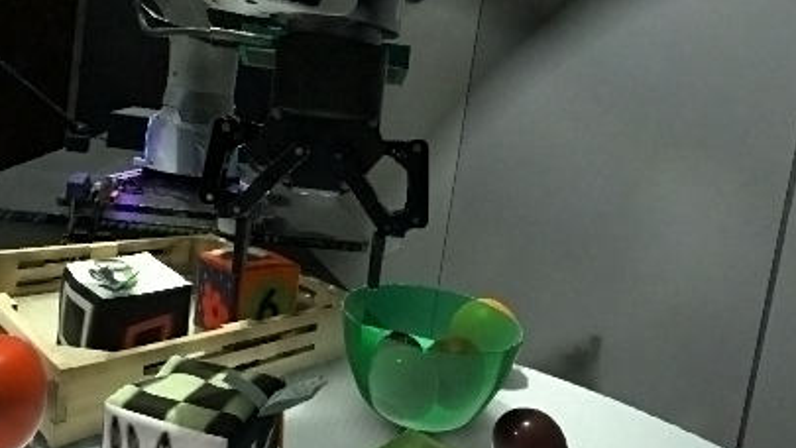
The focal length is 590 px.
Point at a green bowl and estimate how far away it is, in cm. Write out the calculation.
Pixel: (466, 390)
Opposite edges: (344, 342), (507, 375)
Size in the image = √((507 - 344)² + (375 - 342)²) = 166 px
Physical size ≈ 12.9 cm
Depth = focal length × physical size / size in the image = 590 × 12.9 / 166 = 45.8 cm
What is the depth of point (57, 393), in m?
0.39
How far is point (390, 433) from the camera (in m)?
0.46
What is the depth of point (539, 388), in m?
0.58
